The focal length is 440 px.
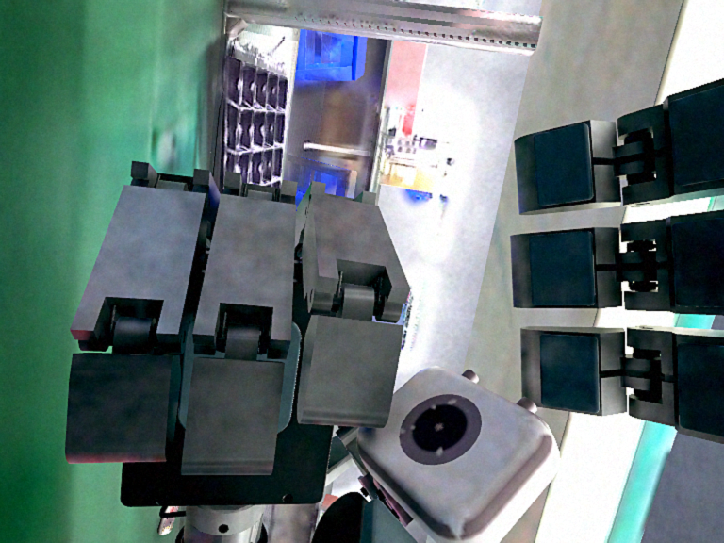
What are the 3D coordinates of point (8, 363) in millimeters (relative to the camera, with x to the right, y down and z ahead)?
(-349, 91, 434)

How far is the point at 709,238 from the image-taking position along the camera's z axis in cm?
11.0

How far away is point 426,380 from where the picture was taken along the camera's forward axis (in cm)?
14.1

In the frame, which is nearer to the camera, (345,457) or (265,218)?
(265,218)

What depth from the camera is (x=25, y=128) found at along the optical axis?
408 millimetres

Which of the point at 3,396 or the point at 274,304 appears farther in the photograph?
the point at 3,396

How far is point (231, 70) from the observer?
74.2 cm

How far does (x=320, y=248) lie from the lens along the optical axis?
13.1 cm

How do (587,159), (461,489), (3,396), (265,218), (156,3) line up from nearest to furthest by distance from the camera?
1. (461,489)
2. (587,159)
3. (265,218)
4. (3,396)
5. (156,3)

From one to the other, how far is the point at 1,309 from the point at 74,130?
0.637 ft

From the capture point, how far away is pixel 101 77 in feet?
1.59

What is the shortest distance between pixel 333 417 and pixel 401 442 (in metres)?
0.02

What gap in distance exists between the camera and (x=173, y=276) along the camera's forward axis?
0.13 meters

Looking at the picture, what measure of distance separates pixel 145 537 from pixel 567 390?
0.88m

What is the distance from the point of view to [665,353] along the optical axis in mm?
124

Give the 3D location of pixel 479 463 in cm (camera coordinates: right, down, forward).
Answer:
(2.9, 4.7, 10.8)

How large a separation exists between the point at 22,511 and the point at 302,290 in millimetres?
508
